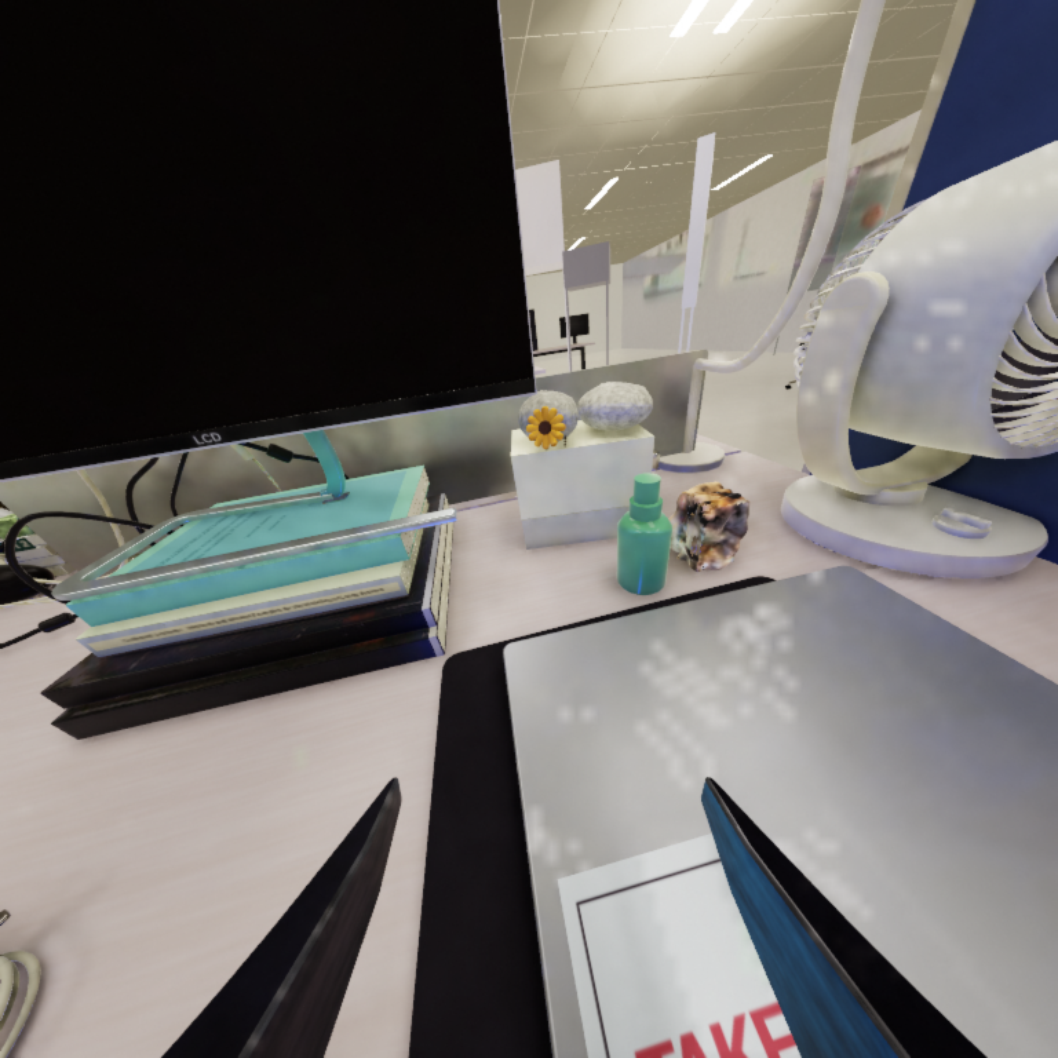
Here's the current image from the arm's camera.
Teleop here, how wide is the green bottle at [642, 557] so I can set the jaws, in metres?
0.045 metres.

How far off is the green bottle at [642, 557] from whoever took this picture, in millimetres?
281 millimetres.

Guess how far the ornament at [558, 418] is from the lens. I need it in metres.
0.287 metres.

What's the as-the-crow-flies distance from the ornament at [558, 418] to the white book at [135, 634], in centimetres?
39.0 centimetres.

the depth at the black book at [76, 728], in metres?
0.246 metres.

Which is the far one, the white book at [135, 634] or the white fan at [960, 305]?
The white book.

